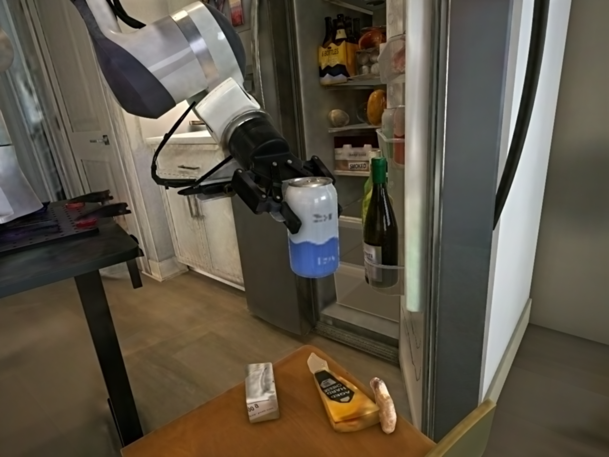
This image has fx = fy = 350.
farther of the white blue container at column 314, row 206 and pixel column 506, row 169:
Pixel column 506, row 169
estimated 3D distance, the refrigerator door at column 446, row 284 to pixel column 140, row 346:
155.4 cm
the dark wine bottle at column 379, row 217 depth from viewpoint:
77.3 cm
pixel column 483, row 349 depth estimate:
103.5 cm
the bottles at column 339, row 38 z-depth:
130.4 cm
